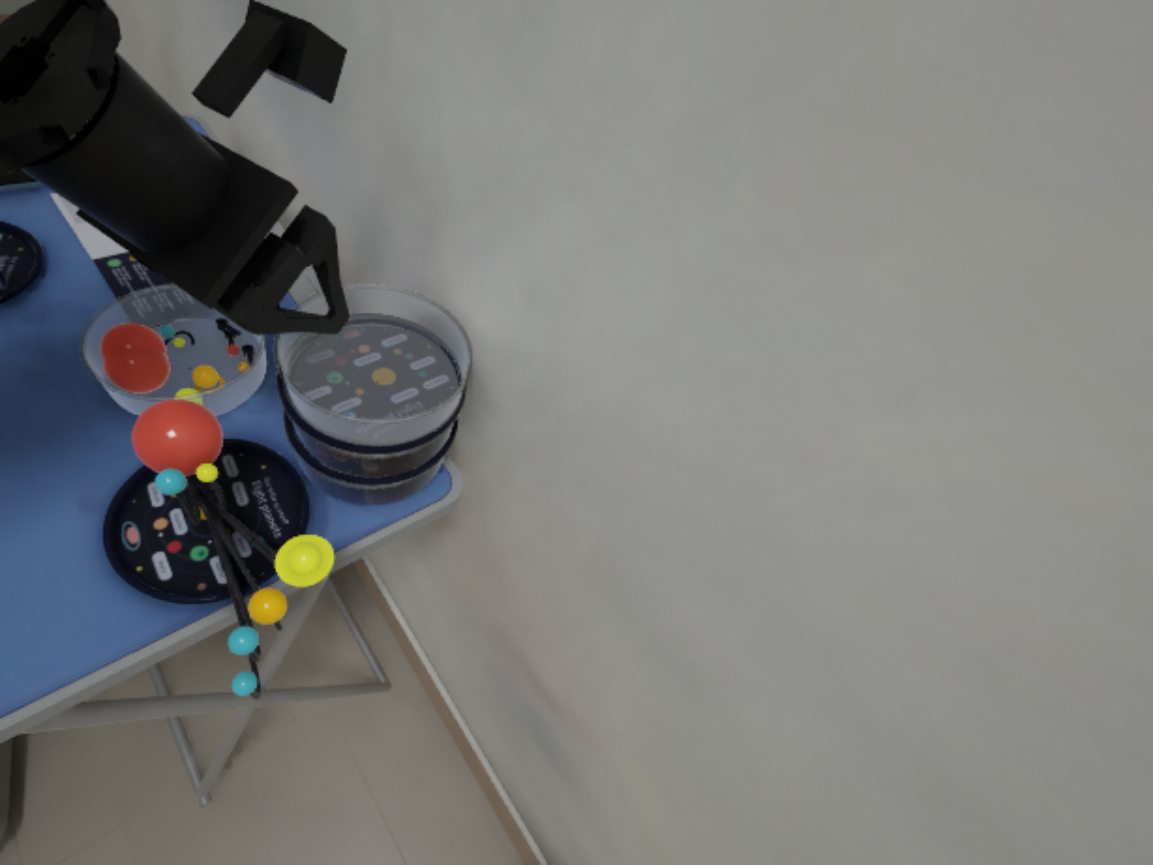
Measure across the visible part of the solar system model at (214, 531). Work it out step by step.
True size ≈ 12.3 cm
Opposite edges: (171, 601), (268, 447)
Apparent size = √((268 − 171)² + (601 − 447)²) = 182 px
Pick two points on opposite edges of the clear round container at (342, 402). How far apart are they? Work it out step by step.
True size ≈ 12.6 cm
Opposite edges: (304, 422), (449, 313)
Apparent size = √((449 − 304)² + (422 − 313)²) = 181 px
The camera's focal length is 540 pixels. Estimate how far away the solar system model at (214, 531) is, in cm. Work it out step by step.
Distance from the camera = focal length × true size / apparent size = 540 × 12.3 / 182 = 36.5 cm
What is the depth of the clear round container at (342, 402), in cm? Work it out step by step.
Distance from the camera = focal length × true size / apparent size = 540 × 12.6 / 181 = 37.6 cm
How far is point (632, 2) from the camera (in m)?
0.191
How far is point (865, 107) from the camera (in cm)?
15.0
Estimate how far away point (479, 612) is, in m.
0.611
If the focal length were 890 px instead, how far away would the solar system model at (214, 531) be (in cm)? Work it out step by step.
Distance from the camera = focal length × true size / apparent size = 890 × 12.3 / 182 = 60.1 cm
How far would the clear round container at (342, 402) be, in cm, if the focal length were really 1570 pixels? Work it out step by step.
Distance from the camera = focal length × true size / apparent size = 1570 × 12.6 / 181 = 109.3 cm
